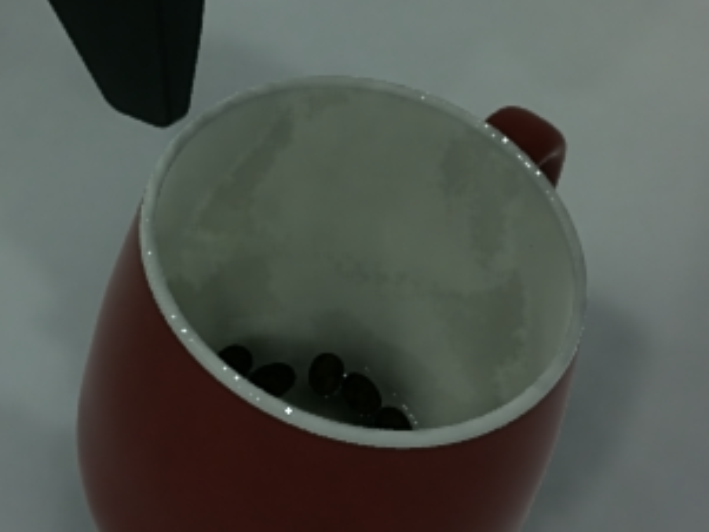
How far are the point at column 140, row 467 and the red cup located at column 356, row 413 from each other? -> ~85 mm
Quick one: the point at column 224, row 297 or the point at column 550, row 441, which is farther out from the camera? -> the point at column 224, row 297
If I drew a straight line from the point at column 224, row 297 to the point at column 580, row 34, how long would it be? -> ~170 mm
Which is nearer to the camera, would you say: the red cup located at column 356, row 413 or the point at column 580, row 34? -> the red cup located at column 356, row 413
